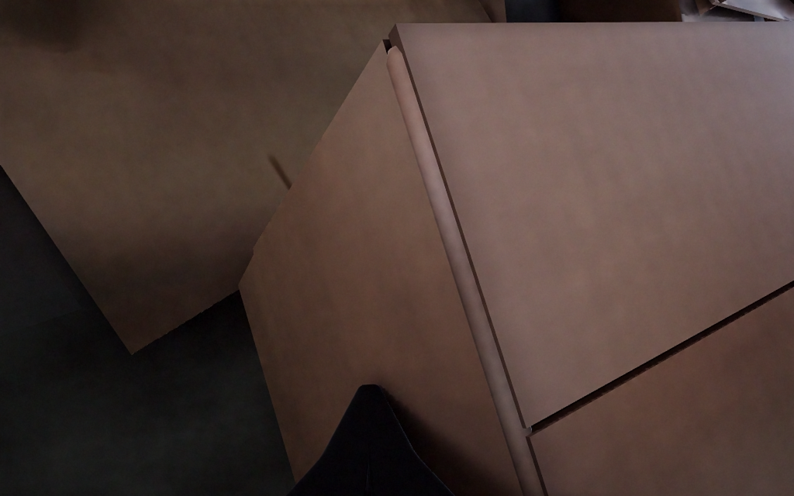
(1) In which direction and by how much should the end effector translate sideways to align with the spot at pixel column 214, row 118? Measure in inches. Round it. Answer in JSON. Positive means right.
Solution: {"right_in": -4}
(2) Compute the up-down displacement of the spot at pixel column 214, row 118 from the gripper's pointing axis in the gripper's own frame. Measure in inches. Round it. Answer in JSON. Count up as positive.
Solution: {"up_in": 1}
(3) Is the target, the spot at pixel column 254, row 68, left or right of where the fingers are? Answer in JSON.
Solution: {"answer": "left"}
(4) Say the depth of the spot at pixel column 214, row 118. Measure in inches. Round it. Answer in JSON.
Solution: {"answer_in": 12}
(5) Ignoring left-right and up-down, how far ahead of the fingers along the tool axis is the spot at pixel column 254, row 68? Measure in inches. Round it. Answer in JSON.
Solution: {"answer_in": 10}
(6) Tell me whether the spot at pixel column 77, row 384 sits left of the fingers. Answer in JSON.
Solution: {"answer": true}
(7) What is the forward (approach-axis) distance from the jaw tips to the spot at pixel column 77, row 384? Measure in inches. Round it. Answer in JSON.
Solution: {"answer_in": 5}
